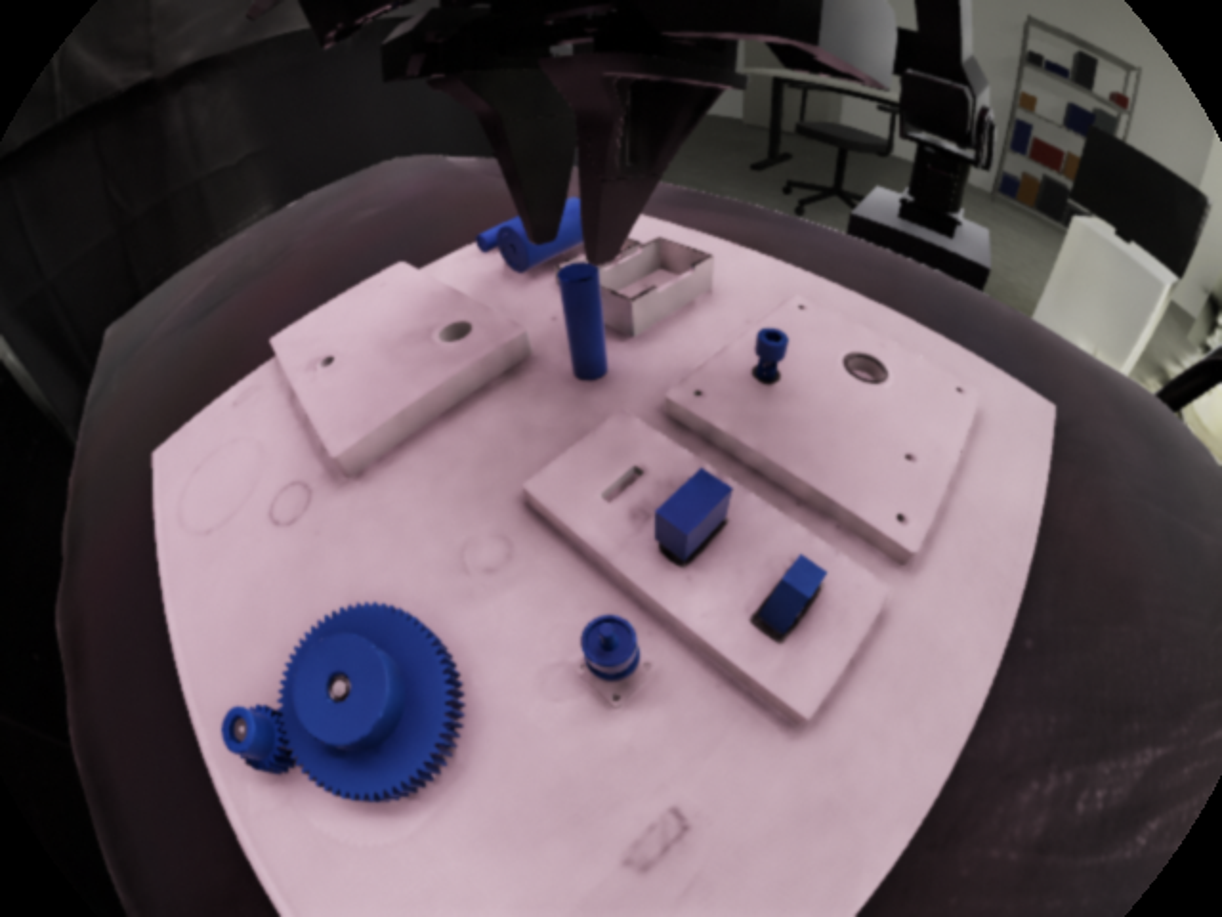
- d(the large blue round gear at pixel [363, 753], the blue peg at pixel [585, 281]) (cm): 17.1
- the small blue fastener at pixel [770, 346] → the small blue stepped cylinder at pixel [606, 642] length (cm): 12.4
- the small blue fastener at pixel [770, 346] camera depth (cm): 17.0
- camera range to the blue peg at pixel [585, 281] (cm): 16.7
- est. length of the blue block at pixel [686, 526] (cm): 2.5
